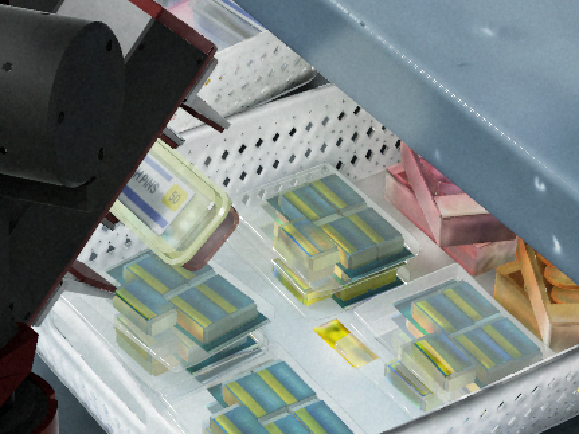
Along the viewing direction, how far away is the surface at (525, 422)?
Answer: ~114.0 centimetres
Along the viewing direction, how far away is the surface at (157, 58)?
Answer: ~94.5 centimetres
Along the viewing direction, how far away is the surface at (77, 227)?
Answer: ~97.7 centimetres
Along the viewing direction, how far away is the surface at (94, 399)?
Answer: ~112.8 centimetres
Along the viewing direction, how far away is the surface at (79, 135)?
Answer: ~76.5 centimetres
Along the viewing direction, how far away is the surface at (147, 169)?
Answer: ~110.0 centimetres
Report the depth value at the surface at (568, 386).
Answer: ~114.0 centimetres
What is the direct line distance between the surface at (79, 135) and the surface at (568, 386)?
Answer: ~45.0 centimetres
